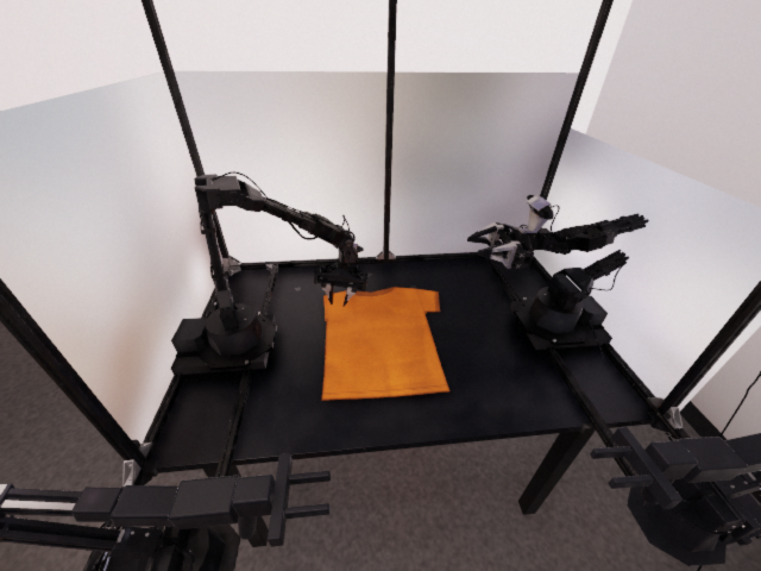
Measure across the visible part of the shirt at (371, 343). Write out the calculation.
Actual span: about 31.3 cm
Edge pixels: (325, 347), (432, 338)
Apparent span = sqrt((432 - 325)^2 + (347 - 338)^2) = 107 px
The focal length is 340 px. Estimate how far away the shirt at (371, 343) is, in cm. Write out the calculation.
Distance from the camera = focal length * actual span / apparent span = 340 * 31.3 / 107 = 99.5 cm
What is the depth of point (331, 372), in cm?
90.2
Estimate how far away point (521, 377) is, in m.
0.904
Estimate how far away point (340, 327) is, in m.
1.038
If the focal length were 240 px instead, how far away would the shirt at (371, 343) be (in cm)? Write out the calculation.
Distance from the camera = focal length * actual span / apparent span = 240 * 31.3 / 107 = 70.2 cm
